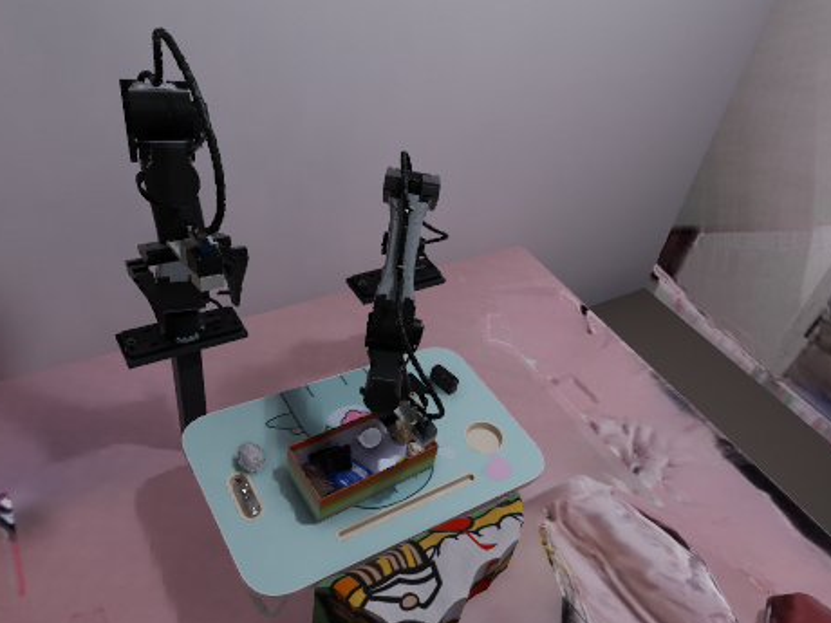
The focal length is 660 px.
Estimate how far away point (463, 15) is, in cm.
160.9
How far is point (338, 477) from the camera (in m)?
1.18
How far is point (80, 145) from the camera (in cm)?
128.0
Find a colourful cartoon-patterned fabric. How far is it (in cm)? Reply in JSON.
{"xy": [382, 589], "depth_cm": 102.7}
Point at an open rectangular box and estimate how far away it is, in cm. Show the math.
Pixel: (382, 464)
Edges: (345, 422), (379, 492)
Apparent span = sqrt((379 - 345)^2 + (492 - 422)^2) = 78 px
Real span ≈ 14.3 cm
Depth = focal length * real span / apparent span = 660 * 14.3 / 78 = 121.0 cm
